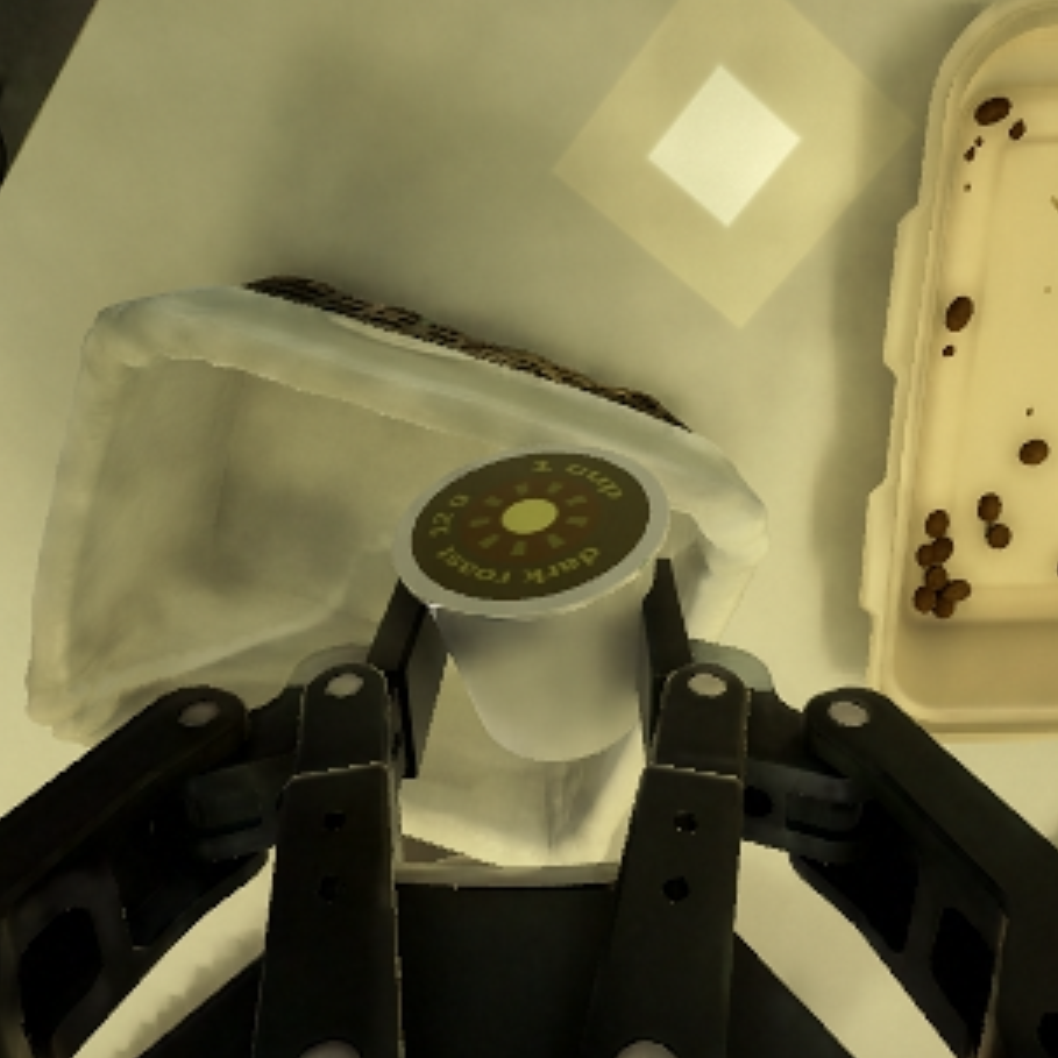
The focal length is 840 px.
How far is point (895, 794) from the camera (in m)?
0.10
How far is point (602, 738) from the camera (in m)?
0.16
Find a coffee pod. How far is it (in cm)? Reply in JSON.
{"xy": [539, 546], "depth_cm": 14.2}
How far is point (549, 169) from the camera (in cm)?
27.3
